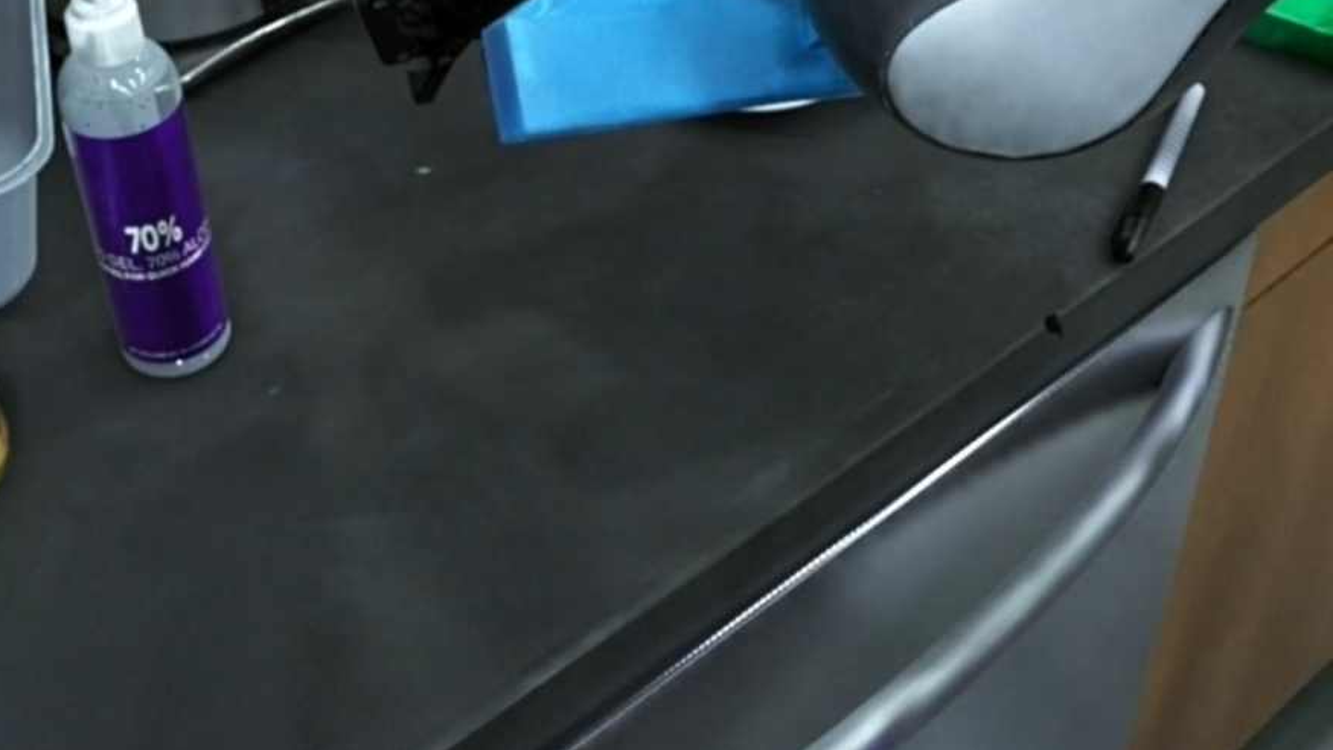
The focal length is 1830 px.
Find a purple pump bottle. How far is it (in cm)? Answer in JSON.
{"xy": [160, 282], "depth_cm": 74.4}
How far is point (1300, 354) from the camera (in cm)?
109.1
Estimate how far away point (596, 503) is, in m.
0.71
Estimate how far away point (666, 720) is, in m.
0.71
